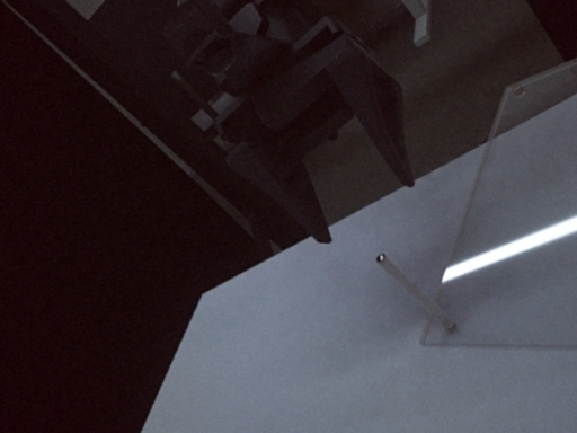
what is distance of the spot at pixel (484, 49) to the camera
(A) 320.7 cm (B) 194.1 cm
(B)
Give me the range from the camera to the spot at pixel (336, 114).
(A) 62.9 cm (B) 33.2 cm
(B)
What is the depth value of the spot at pixel (262, 155)?
(A) 31.4 cm (B) 139.0 cm (C) 66.1 cm
(A)
Of the spot at pixel (219, 187) and the spot at pixel (45, 302), which one is farther from the camera?
(A) the spot at pixel (219, 187) (B) the spot at pixel (45, 302)
(A)
Is the spot at pixel (568, 12) at a shallower depth than the spot at pixel (0, 276)?
(A) No (B) Yes
(B)
